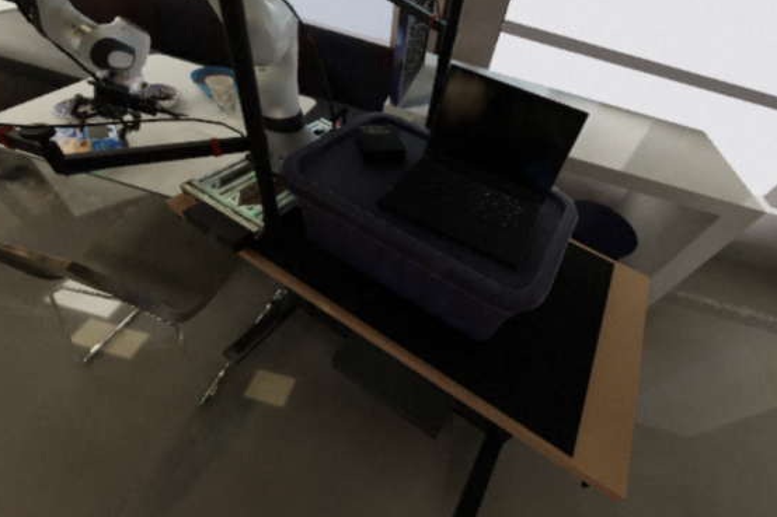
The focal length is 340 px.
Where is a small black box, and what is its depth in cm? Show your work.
Location: (377, 149)
Opposite edges: (357, 145), (404, 145)
Size in the image = 404 − 357 = 47 px
True size ≈ 10.8 cm
Distance from the camera = focal length × true size / size in the image = 340 × 10.8 / 47 = 78.1 cm
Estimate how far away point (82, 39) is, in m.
0.819
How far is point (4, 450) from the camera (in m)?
1.107
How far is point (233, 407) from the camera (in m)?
1.310
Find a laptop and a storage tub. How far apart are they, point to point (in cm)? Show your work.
Laptop: at (476, 184), depth ≈ 78.0 cm
Storage tub: at (366, 251), depth ≈ 74.7 cm
Offset in the image plane ≈ 28.9 cm
Depth offset = 78.0 − 74.7 = 3.3 cm
Distance = √(offset in the image plane² + depth offset²) = √(28.9² + 3.3²) = 29.1 cm
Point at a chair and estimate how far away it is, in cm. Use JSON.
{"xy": [147, 248], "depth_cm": 121.4}
